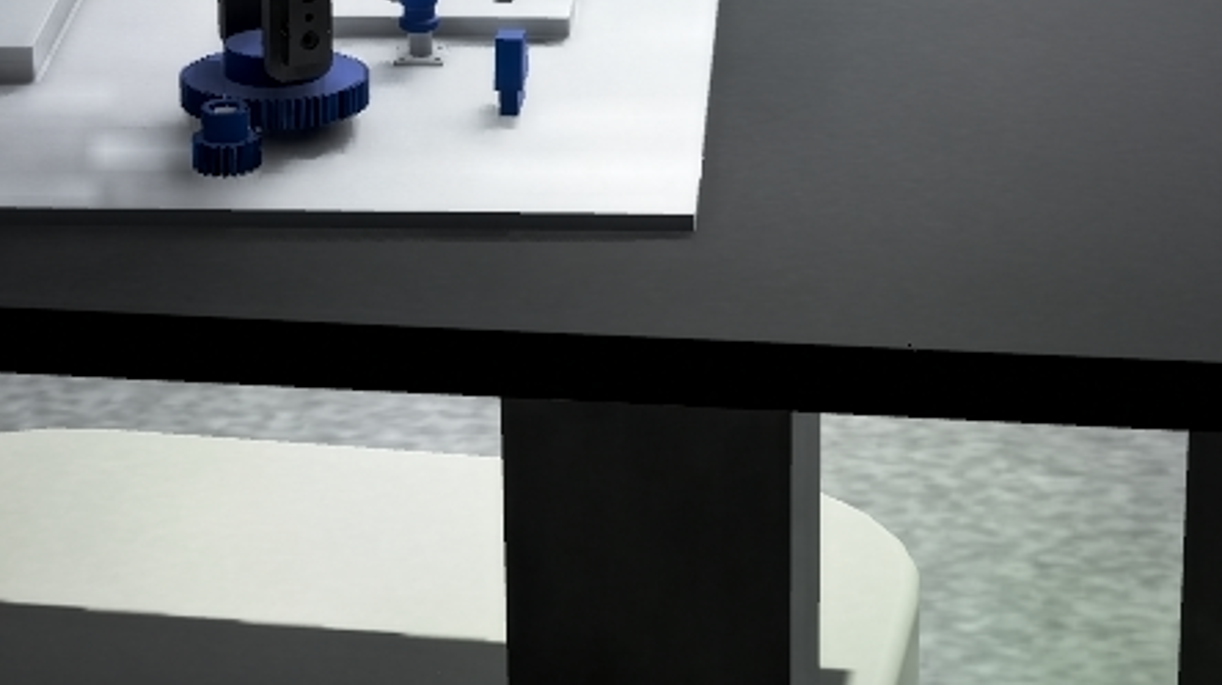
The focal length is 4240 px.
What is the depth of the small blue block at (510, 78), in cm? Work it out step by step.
Real size: about 2.9 cm
Opposite edges: (510, 30), (510, 115)
Size in the image = 115 - 30 = 85 px
Distance = focal length * real size / size in the image = 4240 * 2.9 / 85 = 144.7 cm
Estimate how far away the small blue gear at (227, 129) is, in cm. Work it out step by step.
Real size: about 2.6 cm
Opposite edges: (227, 99), (227, 176)
Size in the image = 176 - 99 = 77 px
Distance = focal length * real size / size in the image = 4240 * 2.6 / 77 = 143.2 cm
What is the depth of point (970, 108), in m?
1.435
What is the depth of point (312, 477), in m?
2.510
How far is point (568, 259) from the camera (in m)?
1.319
